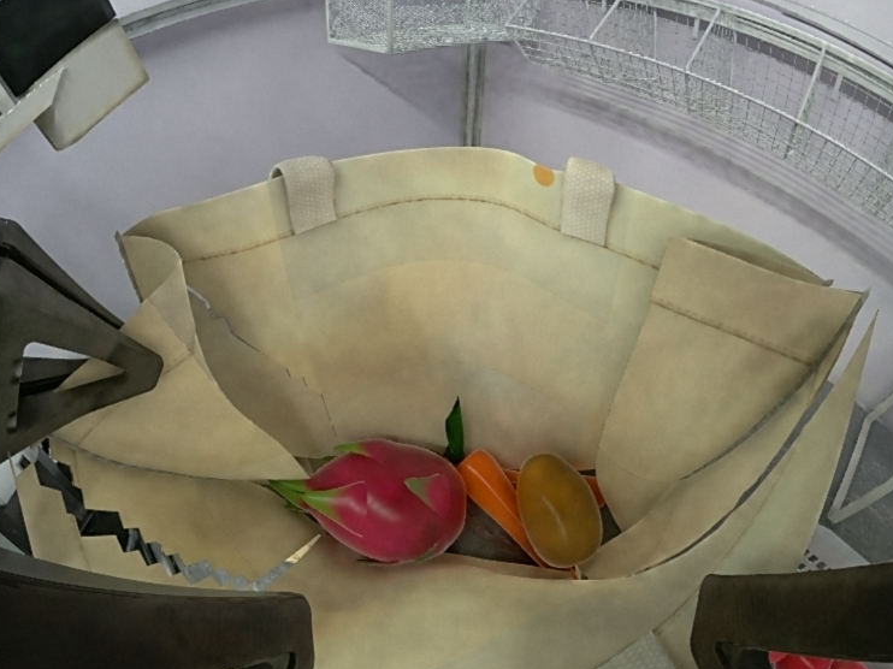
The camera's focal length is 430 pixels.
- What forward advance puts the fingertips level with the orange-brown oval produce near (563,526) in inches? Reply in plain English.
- Estimated 9 inches.
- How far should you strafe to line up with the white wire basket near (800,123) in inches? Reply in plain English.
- That's 10 inches right.
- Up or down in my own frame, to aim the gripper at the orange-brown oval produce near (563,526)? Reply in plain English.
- Go down.
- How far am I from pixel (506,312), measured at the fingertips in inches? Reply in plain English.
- My estimate: 9 inches.
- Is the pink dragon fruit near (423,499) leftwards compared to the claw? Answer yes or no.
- yes
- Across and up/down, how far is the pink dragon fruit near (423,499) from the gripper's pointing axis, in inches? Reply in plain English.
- You'd move 2 inches left and 1 inch down.
